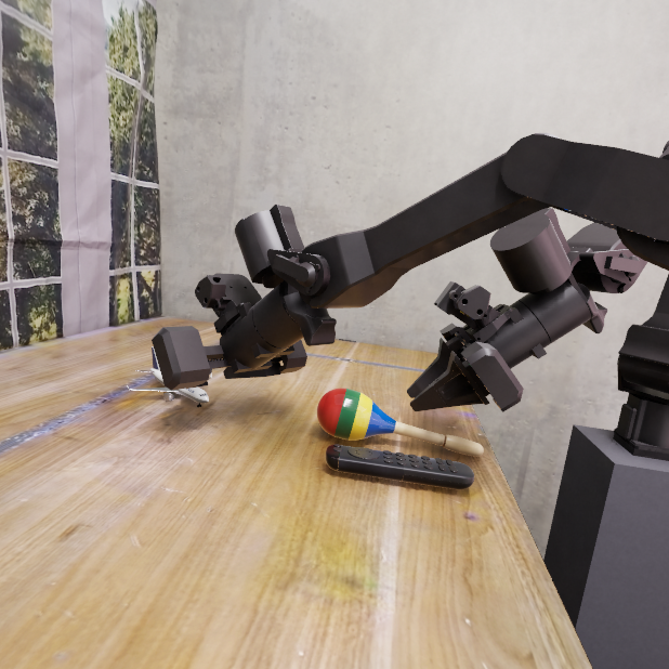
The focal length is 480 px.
Check whether the spot at pixel <145, 41> lies at a greater depth than the maraca seen at <361, 412>.
Answer: Yes
What's the 3D distance the maraca seen at <361, 412> to the spot at pixel <405, 618>?
Answer: 25.5 cm
dist the spot at pixel <145, 41> to the spot at pixel <425, 121>?
Answer: 65.5 cm
Check if the spot at pixel <425, 121> is closer to camera than the spot at pixel <118, 648>.
Answer: No
Where along the depth axis is the spot at pixel <419, 519>, counting from the camera?
Answer: 39.5 cm
Let me check the distance from the spot at pixel <645, 187> to the spot at pixel <205, 9>.
Answer: 123.4 cm
distance from the spot at pixel <419, 519> to the spot at pixel <118, 648>?
Answer: 24.1 cm
